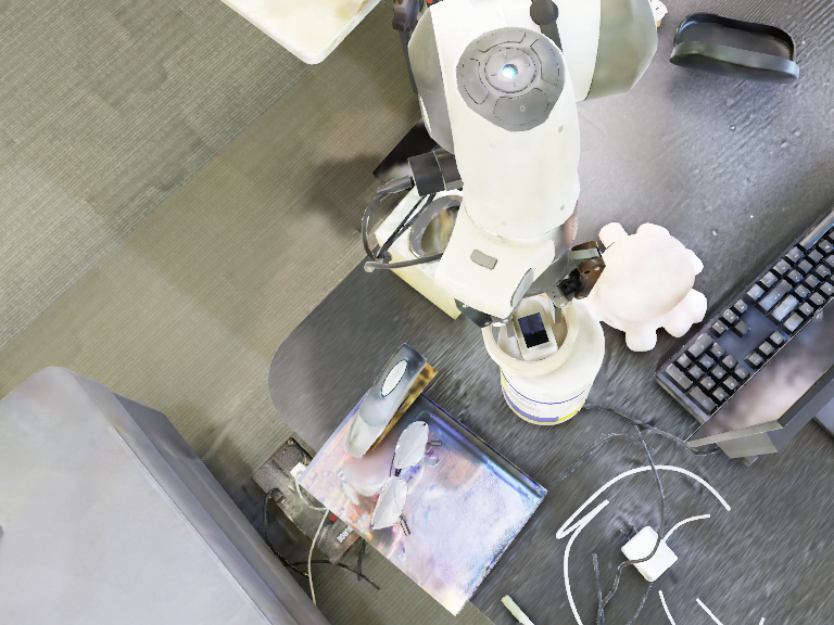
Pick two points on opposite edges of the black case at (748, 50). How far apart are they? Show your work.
Actual size ≈ 16.7 cm
Edges: (674, 36), (794, 59)
Size in the image = √((794 - 674)² + (59 - 36)²) = 122 px
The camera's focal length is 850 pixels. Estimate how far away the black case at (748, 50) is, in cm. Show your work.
Depth = focal length · actual size / size in the image = 850 · 16.7 / 122 = 116.4 cm
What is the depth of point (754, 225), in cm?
111.6
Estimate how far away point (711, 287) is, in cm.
109.6
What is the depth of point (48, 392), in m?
1.404
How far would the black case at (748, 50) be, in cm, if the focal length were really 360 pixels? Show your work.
Depth = focal length · actual size / size in the image = 360 · 16.7 / 122 = 49.3 cm
